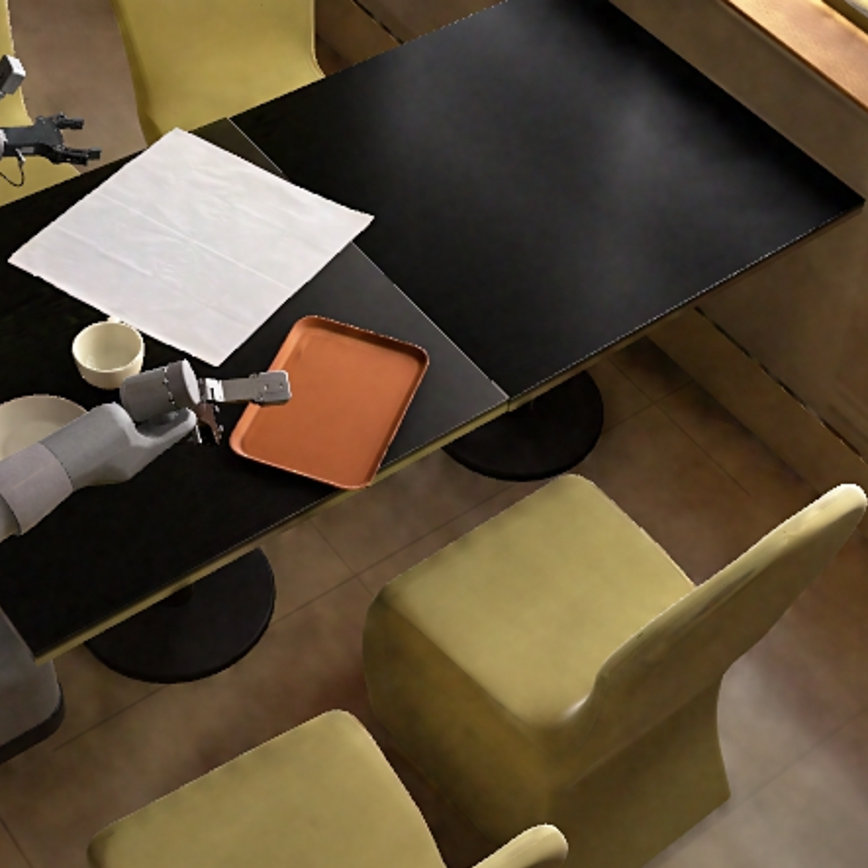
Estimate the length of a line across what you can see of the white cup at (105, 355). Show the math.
True size: about 10.5 cm
Opposite edges: (78, 369), (140, 338)
Size in pixels = sqrt((140 - 78)^2 + (369 - 338)^2) = 69 px
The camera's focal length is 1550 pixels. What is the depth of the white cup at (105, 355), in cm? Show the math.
Depth = focal length * true size / size in pixels = 1550 * 10.5 / 69 = 235.9 cm
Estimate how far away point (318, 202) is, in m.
2.625
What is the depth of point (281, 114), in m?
2.766
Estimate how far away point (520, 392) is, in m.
2.396
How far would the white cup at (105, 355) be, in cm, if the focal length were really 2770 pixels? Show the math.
Depth = focal length * true size / size in pixels = 2770 * 10.5 / 69 = 421.5 cm
